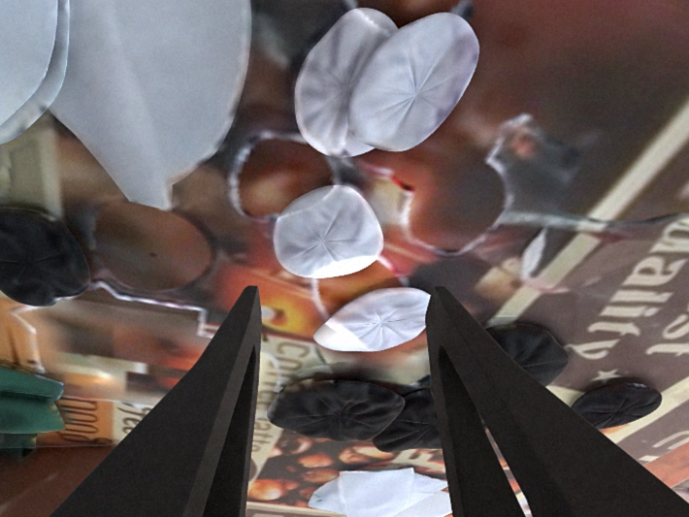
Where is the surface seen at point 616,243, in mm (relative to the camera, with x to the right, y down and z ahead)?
(89, -5, 160)

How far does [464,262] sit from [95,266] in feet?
0.41

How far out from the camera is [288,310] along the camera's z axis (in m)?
0.18

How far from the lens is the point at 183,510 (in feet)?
0.20

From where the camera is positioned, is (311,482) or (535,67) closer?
(535,67)

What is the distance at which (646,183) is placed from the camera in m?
0.14

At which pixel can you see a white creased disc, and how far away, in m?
[390,112], 0.109 m

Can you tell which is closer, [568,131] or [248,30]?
[248,30]

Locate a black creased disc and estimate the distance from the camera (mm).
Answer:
[296,401], 211 mm

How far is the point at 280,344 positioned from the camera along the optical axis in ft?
0.63

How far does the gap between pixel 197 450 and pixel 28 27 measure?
0.09 meters

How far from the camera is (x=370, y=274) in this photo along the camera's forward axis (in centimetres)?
16.5

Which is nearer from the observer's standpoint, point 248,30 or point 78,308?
point 248,30

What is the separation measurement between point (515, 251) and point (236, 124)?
10.0 centimetres

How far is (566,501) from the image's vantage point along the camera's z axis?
6.6 centimetres

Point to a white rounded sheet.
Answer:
(174,11)

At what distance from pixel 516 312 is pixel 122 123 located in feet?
0.49

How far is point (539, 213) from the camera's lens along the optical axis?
0.15 metres

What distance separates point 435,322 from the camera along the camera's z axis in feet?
0.40

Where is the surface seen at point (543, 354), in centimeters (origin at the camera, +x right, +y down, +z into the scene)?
(7.9, 3.8, 19.4)
